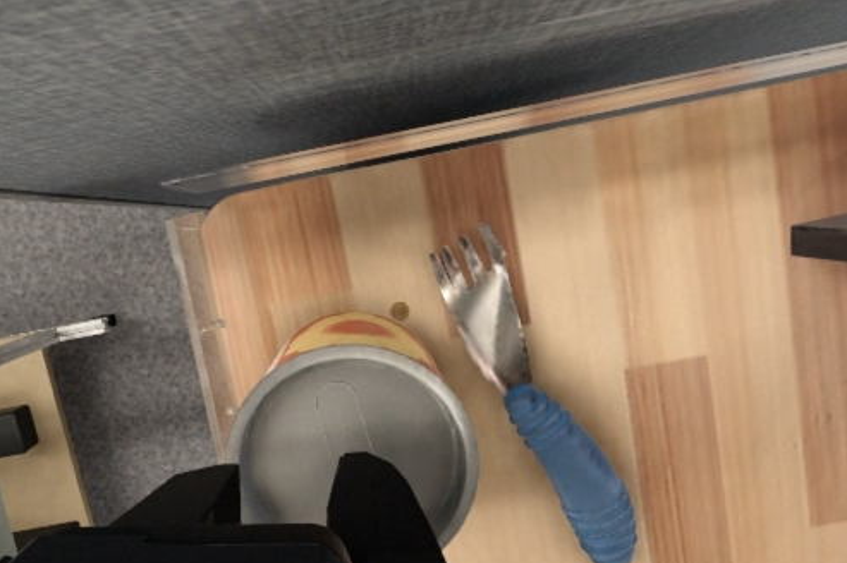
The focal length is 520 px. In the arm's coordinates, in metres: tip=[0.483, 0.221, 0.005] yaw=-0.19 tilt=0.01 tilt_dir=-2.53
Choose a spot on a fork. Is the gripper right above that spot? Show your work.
Fork: pixel (569, 471)
Spot straight below the gripper: (302, 449)
Offset right in the image ≈ 0.086 m
Offset up in the image ≈ -0.021 m
Image right, in the arm's axes = (cos(yaw), sin(yaw)) = (cos(-0.19), sin(-0.19)) = (0.982, -0.189)
Image up, in the arm's axes = (-sin(yaw), cos(yaw)) = (0.189, 0.982)
Move = offset right × image right + offset up × image up = 0.086 × (0.982, -0.189) + (-0.021) × (0.189, 0.982) = (0.080, -0.037) m
Goal = tip + move = (0.483, 0.221) + (0.080, -0.037) = (0.563, 0.184) m
Length of the move = √(0.080² + (-0.037)²) = 0.088 m
Lined up (within 0.02 m)? 0.088 ≥ 0.02, so no
